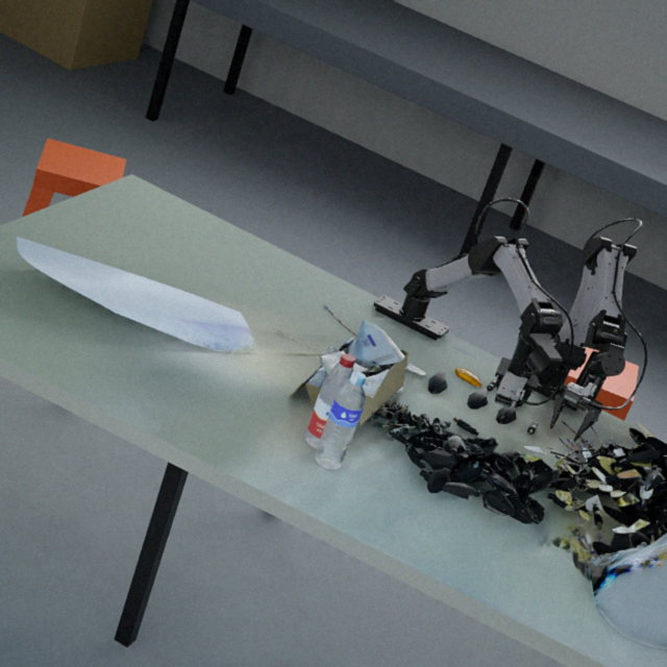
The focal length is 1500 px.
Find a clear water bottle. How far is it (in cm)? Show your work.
Location: (338, 434)
Edge pixels: (326, 421), (354, 431)
Size in the image = √((354 - 326)² + (431 - 421)²) = 30 px
True size ≈ 6.2 cm
Distance from the camera = focal length × true size / size in the image = 1500 × 6.2 / 30 = 310.0 cm
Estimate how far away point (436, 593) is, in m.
2.945
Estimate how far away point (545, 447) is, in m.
3.538
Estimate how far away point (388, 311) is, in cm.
388.4
